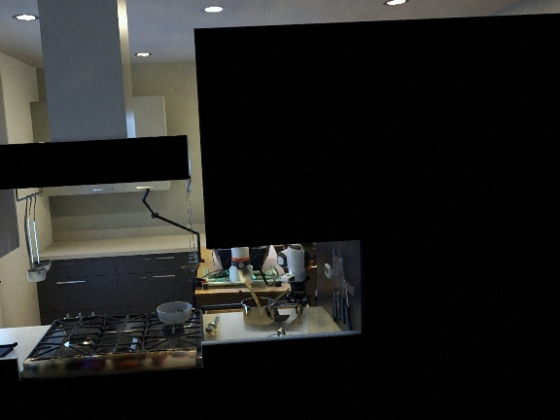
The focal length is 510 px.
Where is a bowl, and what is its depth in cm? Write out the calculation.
Pixel: (169, 316)
Opposite edges: (157, 312), (191, 312)
Apparent size = 191 - 157 = 34 px
Real size ≈ 16.8 cm
Distance = focal length · real size / apparent size = 510 · 16.8 / 34 = 252.0 cm
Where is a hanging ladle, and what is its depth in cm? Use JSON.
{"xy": [35, 276], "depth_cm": 220.6}
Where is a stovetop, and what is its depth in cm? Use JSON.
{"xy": [143, 333], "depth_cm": 245.0}
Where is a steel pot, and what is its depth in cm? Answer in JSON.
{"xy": [257, 317], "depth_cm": 252.5}
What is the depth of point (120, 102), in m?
1.959
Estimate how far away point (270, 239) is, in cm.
206.0
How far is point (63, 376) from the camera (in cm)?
218.9
